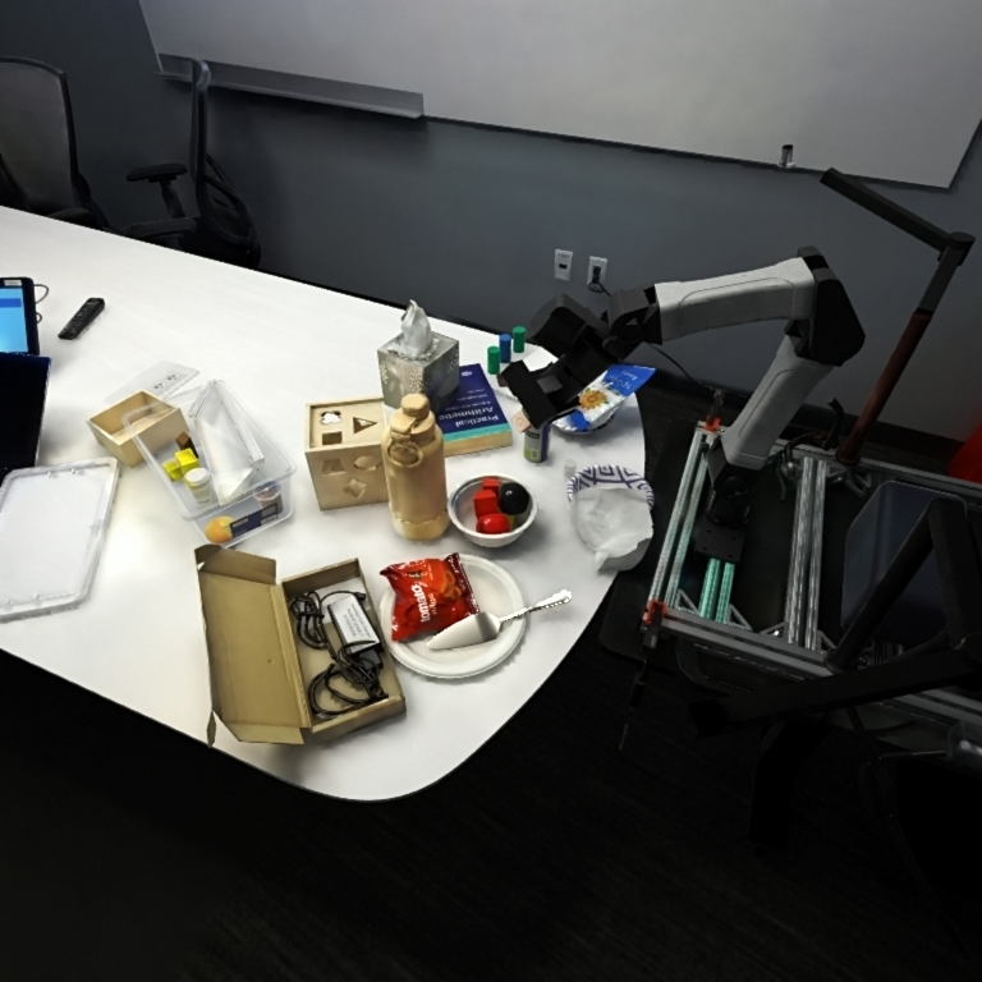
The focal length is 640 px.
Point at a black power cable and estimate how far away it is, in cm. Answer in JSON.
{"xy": [367, 659], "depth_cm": 90.8}
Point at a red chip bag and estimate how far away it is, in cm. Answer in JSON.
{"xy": [426, 587], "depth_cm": 96.5}
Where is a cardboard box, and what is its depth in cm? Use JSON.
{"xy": [256, 668], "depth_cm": 84.2}
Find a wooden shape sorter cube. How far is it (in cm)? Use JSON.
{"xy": [356, 469], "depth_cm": 109.6}
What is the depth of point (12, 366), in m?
1.223
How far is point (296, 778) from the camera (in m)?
0.816
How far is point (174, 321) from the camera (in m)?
1.619
